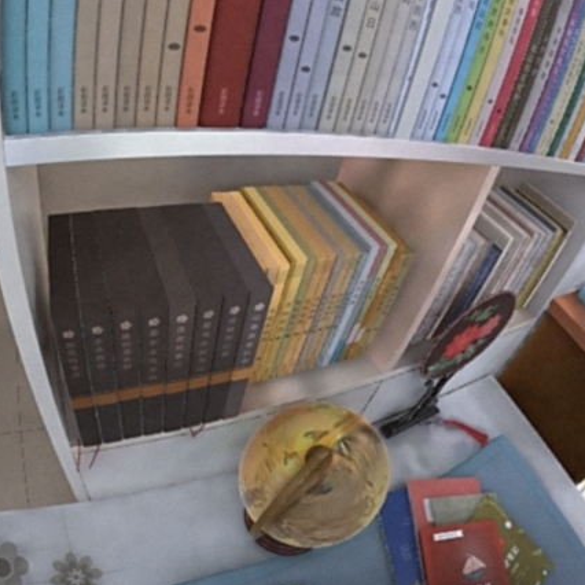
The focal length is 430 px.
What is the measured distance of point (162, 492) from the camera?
2.085 feet

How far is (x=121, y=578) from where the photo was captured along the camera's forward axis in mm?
509

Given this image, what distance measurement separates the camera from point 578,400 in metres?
0.861

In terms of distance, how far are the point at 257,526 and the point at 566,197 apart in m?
0.866

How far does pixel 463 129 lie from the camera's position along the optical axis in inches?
15.73

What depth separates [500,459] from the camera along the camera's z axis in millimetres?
820

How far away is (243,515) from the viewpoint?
642 mm

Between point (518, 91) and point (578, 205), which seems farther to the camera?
point (578, 205)

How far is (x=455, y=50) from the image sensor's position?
1.074 feet

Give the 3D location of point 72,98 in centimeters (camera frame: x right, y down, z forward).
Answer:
(-13.6, -12.0, 22.6)

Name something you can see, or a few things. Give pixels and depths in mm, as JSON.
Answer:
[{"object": "yellow globe", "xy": [323, 457], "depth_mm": 466}]

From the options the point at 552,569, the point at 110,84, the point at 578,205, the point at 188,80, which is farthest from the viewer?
the point at 578,205

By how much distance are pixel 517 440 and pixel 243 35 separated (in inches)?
38.74

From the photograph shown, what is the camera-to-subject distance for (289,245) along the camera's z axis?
501 mm

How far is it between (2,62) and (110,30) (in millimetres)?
70

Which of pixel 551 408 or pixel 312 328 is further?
pixel 551 408

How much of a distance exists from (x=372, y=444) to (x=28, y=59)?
51.2cm

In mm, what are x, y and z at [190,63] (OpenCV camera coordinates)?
(-64, -146, 245)
